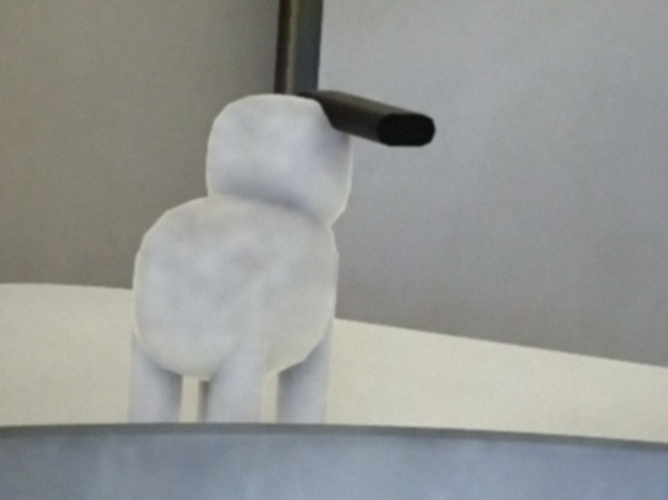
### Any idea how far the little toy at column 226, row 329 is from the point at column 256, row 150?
Roughly 33 mm in a straight line.

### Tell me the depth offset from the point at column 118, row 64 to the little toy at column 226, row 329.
Depth difference is -299 mm.

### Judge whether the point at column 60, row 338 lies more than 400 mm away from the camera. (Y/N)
Y.

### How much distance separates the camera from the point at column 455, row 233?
I'd estimate 855 mm.

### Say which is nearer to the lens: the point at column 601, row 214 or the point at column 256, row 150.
That's the point at column 256, row 150.

